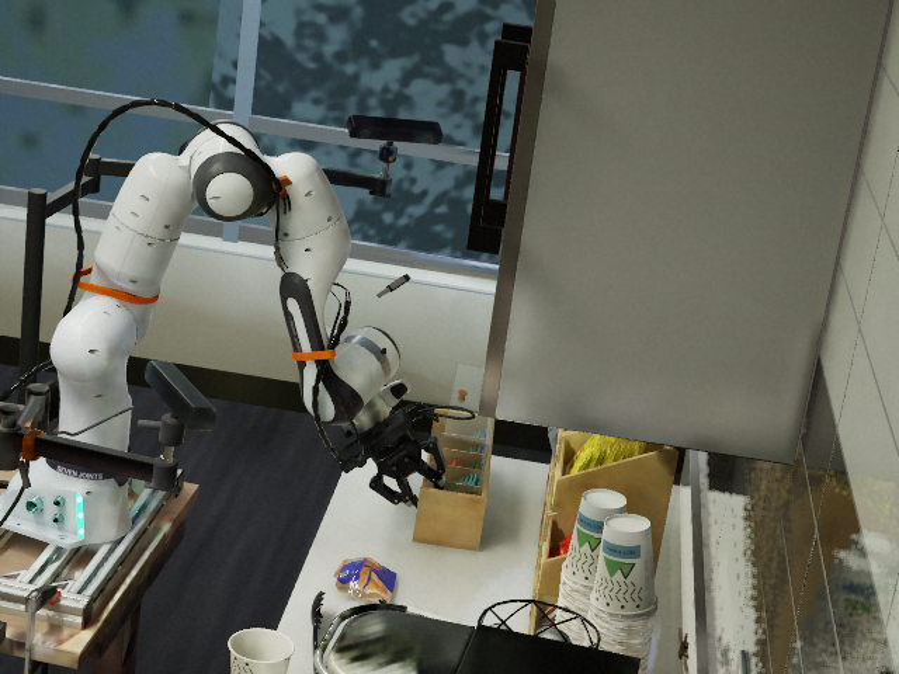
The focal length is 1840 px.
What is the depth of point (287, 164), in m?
2.745
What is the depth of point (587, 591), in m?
2.461
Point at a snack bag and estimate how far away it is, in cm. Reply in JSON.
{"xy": [381, 582], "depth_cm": 284.4}
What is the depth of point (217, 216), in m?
2.685
